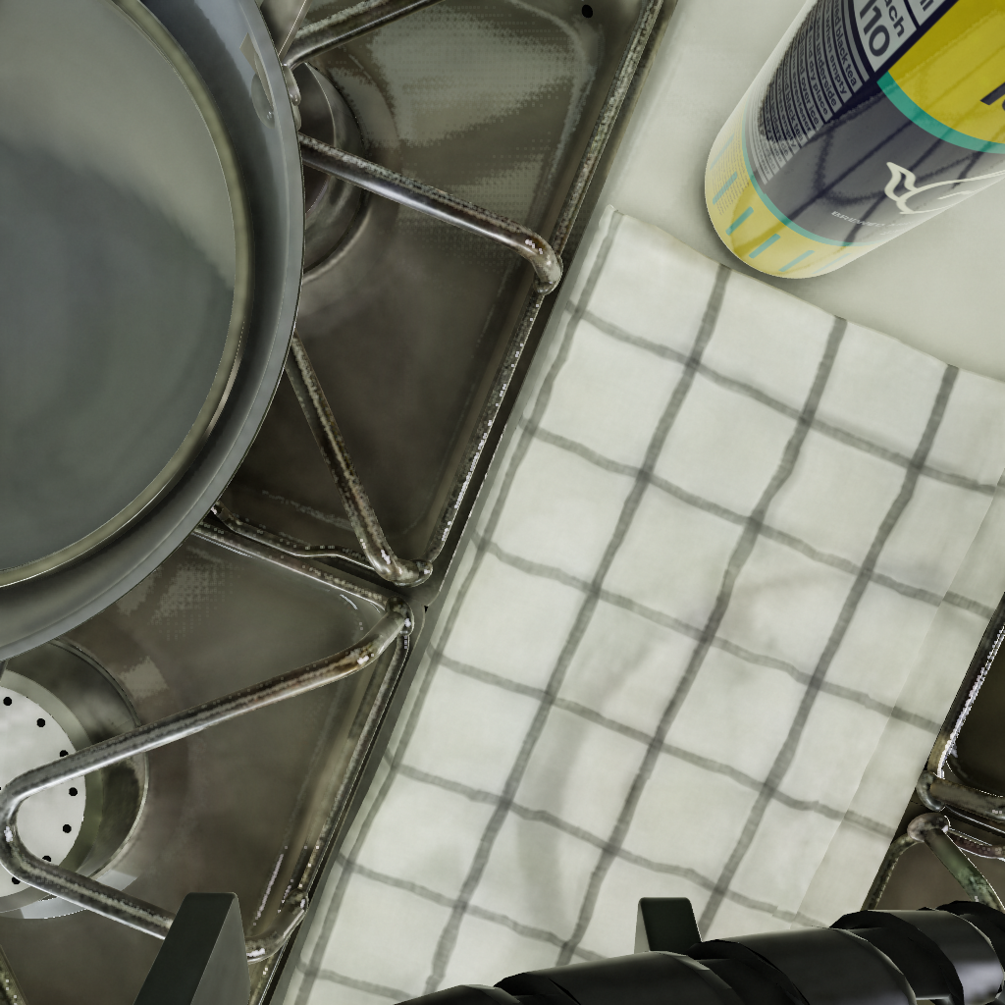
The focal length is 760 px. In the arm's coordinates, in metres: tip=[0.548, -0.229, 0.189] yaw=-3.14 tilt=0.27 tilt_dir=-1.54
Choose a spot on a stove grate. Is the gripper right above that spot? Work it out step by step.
Stove grate: at (298, 378)
Going straight down, the gripper lands at: (478, 675)
Gap right in the picture ≈ -0.049 m
Gap up in the picture ≈ 0.092 m
Picture right, in the arm's axes = (cos(yaw), sin(yaw)) = (cos(-3.14), sin(-3.14)) = (-1.000, -0.002)
Picture up, in the arm's axes = (-sin(yaw), cos(yaw)) = (0.002, -1.000)
Move = gap right × picture right + gap up × picture up = -0.049 × (-1.000, -0.002) + 0.092 × (0.002, -1.000) = (0.049, -0.092) m
Goal = tip + move = (0.548, -0.229) + (0.049, -0.092) = (0.597, -0.321) m
Length of the move = √(0.049² + (-0.092)²) = 0.104 m
Lined up (within 0.02 m)? 0.104 ≥ 0.02, so no
